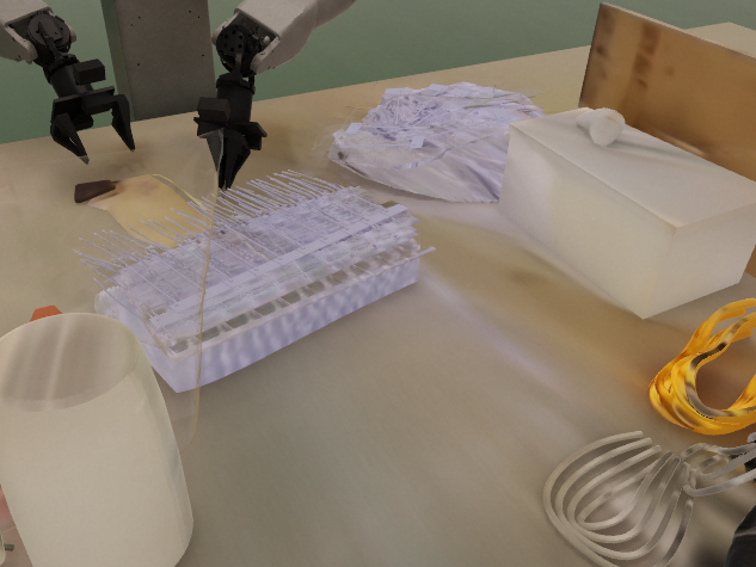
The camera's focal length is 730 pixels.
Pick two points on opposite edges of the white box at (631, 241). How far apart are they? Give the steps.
Physical size ≈ 37.8 cm
Endpoints: (498, 205), (743, 271)
Size in the image = sqrt((743 - 498)^2 + (271 - 205)^2) = 254 px
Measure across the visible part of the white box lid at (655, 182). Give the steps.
Physical size ≈ 35.2 cm
Endpoints: (517, 121), (732, 217)
Size in the image = sqrt((732 - 517)^2 + (217 - 121)^2) = 235 px
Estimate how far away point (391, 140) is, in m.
1.266
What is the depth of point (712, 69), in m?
1.045
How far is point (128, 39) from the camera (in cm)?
144.6
